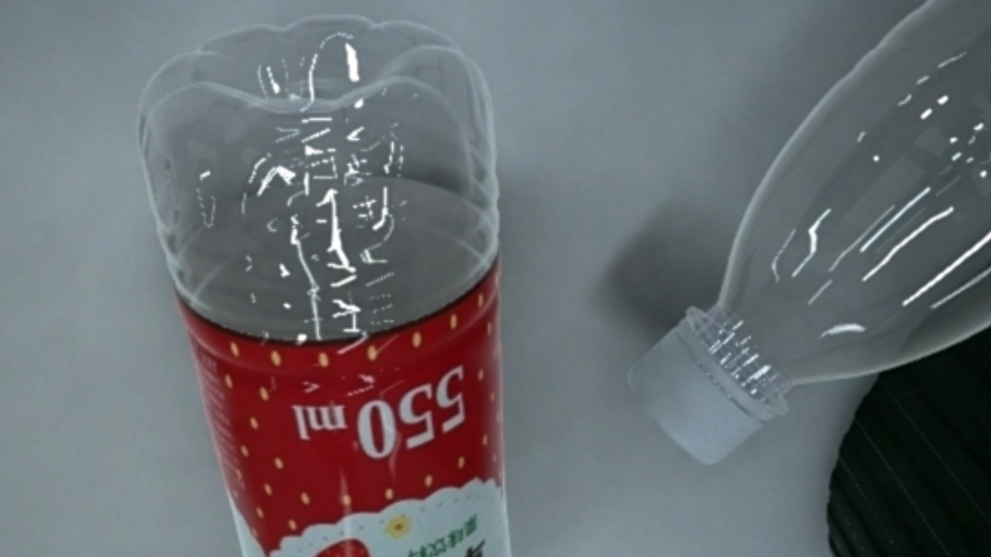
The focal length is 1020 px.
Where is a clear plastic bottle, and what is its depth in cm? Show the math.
Pixel: (365, 474)
Opposite edges: (213, 437), (502, 396)
Size in pixels = √((502 - 213)² + (437 - 396)²) = 292 px
Actual size ≈ 5.8 cm
Distance = focal length · actual size / size in pixels = 1020 · 5.8 / 292 = 20.3 cm
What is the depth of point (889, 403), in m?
0.277
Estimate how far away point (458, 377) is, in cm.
19.2
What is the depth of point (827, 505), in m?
0.311
